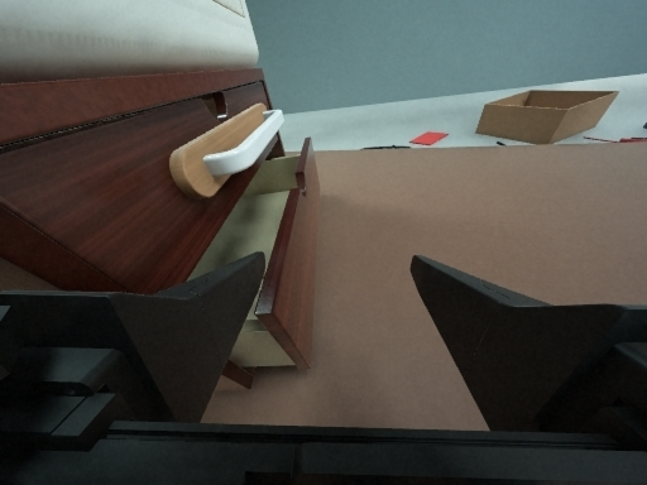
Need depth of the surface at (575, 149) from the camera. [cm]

approximately 38.1 centimetres

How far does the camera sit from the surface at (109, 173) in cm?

approximately 8.3 centimetres

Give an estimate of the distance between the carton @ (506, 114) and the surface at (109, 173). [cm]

approximately 72.8 centimetres

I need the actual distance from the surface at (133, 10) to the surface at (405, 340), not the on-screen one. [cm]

approximately 27.5 centimetres

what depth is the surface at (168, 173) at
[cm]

approximately 11.2 centimetres

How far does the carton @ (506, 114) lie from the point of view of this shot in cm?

approximately 47.7 centimetres

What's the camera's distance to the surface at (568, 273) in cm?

approximately 20.2 centimetres

